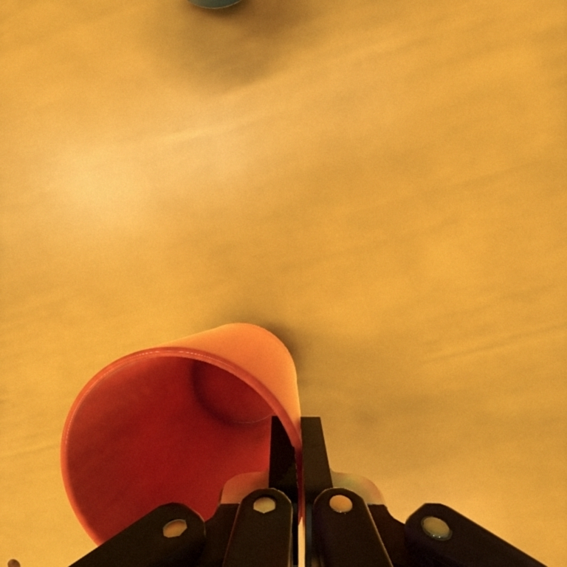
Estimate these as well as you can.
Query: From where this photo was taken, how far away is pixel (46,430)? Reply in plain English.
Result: The camera's distance to pixel (46,430) comes out to 223 millimeters.
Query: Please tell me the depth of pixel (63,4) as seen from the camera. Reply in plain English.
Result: Pixel (63,4) lies at roughly 195 millimeters from the camera.
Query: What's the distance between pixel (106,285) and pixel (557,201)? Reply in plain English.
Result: Measured point to point, pixel (106,285) and pixel (557,201) are 246 millimeters apart.
